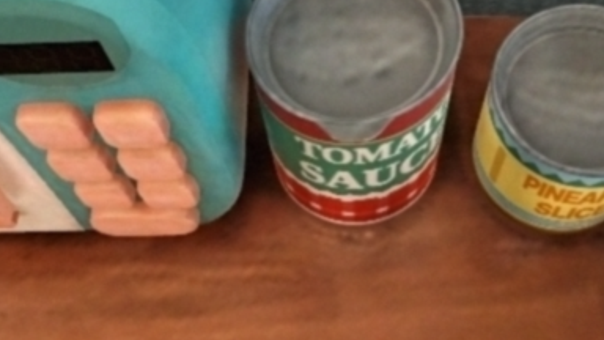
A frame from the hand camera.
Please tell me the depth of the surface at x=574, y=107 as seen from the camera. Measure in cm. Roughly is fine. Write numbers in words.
Twenty-six centimetres.
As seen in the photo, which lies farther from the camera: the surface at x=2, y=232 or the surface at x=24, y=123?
The surface at x=2, y=232.
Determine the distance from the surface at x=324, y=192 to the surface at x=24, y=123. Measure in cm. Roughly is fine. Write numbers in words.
Ten centimetres.
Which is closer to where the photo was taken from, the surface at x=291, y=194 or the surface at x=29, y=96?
The surface at x=29, y=96.
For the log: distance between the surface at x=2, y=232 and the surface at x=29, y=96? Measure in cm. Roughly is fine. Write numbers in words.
Twelve centimetres.
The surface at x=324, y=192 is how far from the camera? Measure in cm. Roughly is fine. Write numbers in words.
Twenty-seven centimetres.
